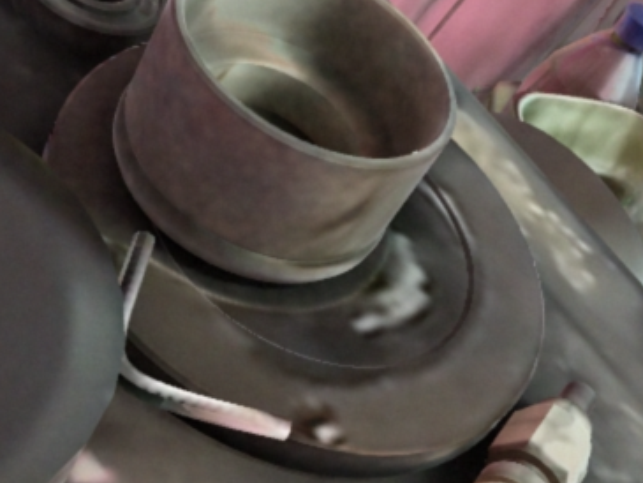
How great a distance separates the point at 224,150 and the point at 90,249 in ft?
0.078

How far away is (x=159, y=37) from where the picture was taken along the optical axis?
6.84 inches

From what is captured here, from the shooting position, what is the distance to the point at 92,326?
0.480 feet

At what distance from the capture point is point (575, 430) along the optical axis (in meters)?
0.185

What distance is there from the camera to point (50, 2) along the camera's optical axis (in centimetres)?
20.3

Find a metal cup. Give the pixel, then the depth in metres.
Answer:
(339, 87), 0.202 metres

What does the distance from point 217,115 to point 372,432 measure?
4.9 centimetres

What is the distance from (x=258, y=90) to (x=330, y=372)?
0.165 feet

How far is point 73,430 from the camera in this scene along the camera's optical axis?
137mm

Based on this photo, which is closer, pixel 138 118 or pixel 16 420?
pixel 16 420

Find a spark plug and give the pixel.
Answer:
(548, 469)

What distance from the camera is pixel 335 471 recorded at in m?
0.175

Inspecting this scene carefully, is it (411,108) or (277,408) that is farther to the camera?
(411,108)

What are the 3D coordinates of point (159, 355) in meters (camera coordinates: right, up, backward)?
(-0.021, -0.015, -0.168)

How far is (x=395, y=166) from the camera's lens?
0.556 feet

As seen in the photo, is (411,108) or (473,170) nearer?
(411,108)

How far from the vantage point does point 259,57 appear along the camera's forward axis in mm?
199

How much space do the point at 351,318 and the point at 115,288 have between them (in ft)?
0.155

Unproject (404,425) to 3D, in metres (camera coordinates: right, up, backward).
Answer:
(0.012, -0.026, -0.178)
